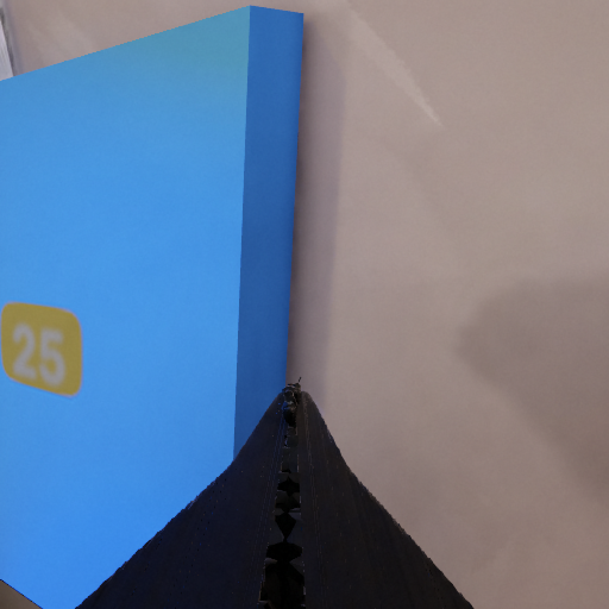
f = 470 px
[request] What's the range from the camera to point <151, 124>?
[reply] 5.7 in
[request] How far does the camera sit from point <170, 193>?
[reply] 5.7 in
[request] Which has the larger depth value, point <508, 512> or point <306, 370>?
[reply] point <306, 370>
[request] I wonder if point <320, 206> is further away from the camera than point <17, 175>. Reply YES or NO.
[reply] NO
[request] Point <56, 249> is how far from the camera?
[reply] 6.9 in
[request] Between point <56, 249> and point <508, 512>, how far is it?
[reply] 6.9 in
